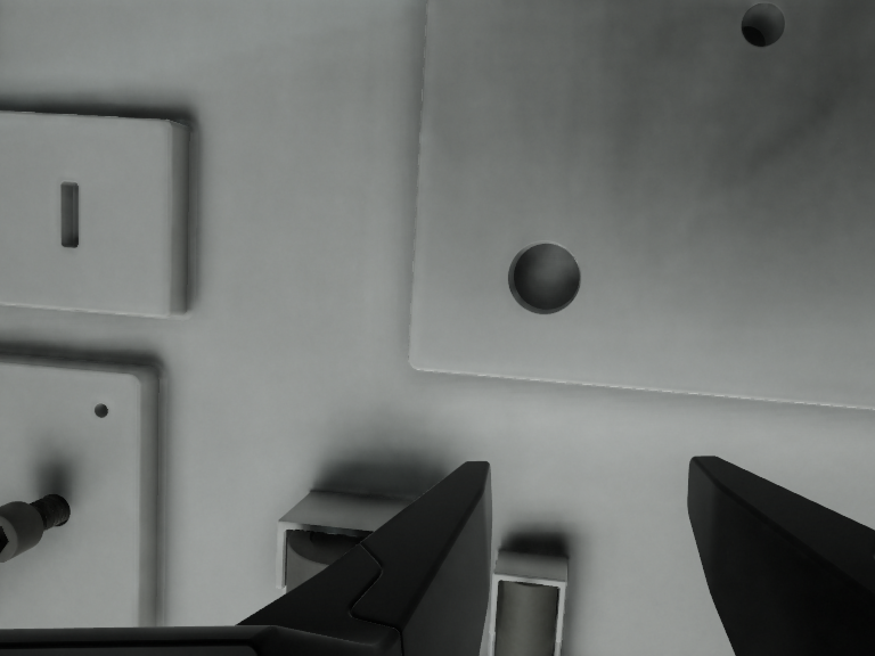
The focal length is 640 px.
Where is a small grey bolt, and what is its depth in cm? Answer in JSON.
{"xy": [9, 526], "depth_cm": 15.4}
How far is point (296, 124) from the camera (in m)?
0.165
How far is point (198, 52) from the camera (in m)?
0.166
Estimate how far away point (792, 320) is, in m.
0.146
